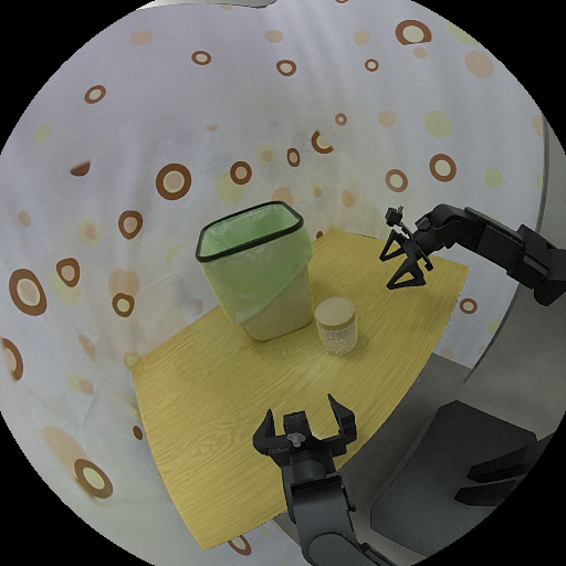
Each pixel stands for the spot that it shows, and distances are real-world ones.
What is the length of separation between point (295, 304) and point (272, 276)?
10.7 centimetres

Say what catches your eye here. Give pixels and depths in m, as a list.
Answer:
- trash bin [259, 276]: 0.409 m
- beige jar lid [335, 314]: 0.407 m

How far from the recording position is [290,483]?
172 mm

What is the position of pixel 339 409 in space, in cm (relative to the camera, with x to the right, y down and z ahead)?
(8.1, 18.1, 26.2)

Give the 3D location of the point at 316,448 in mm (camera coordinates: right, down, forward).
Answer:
(43, 211, 214)

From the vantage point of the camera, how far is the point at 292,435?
0.181 metres

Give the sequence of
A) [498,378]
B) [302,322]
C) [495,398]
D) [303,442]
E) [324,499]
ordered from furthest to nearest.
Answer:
[498,378]
[495,398]
[302,322]
[303,442]
[324,499]

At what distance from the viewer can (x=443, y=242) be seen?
325 millimetres

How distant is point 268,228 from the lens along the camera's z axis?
543 millimetres

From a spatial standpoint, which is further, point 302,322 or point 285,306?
point 302,322

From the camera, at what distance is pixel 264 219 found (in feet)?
1.767

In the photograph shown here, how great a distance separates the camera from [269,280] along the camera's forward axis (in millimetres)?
420

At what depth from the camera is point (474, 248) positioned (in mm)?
313

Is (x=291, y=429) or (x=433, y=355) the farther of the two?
(x=433, y=355)

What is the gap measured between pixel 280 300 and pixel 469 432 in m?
0.906

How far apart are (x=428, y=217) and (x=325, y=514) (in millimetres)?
514

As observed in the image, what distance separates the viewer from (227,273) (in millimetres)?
386

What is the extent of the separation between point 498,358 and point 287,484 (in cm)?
145.9
